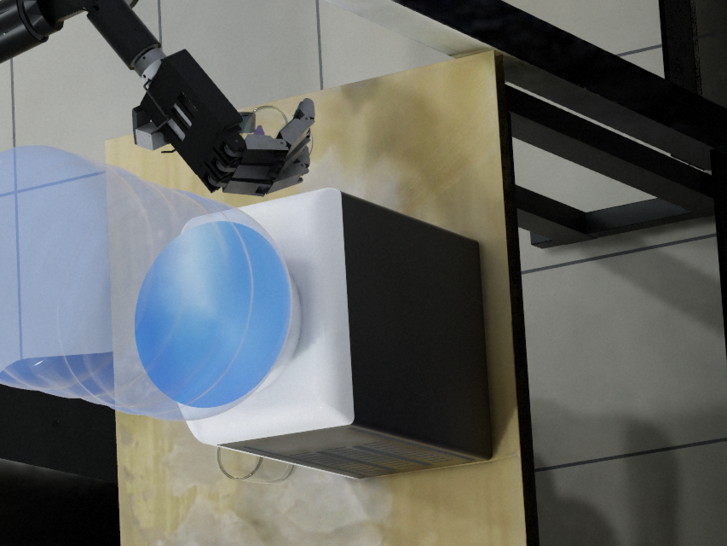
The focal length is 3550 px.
Q: What distance separates the point at x=251, y=440 from the camera, in m?
A: 4.22
Q: How far is the blue water bottle @ x=51, y=260 located from the point at x=548, y=104, in m?
A: 1.04
Q: which is deeper the point at x=687, y=17 or the blue water bottle @ x=51, y=260
A: point at x=687, y=17
Q: Estimate the true distance between the point at x=687, y=17 and the point at x=251, y=440. Measure in m.
A: 1.30
Q: Checking: how far is the point at x=233, y=433 from my camera right now, in m?
A: 4.20
Q: What is the distance between the point at x=442, y=403 and the point at x=325, y=346, measured point to point, in m?
A: 0.25
Q: How far does the point at x=413, y=459 lie from the point of view of this shot, in m?
A: 4.38
Q: What depth does the camera see the point at x=442, y=403 at, in m?
A: 4.33
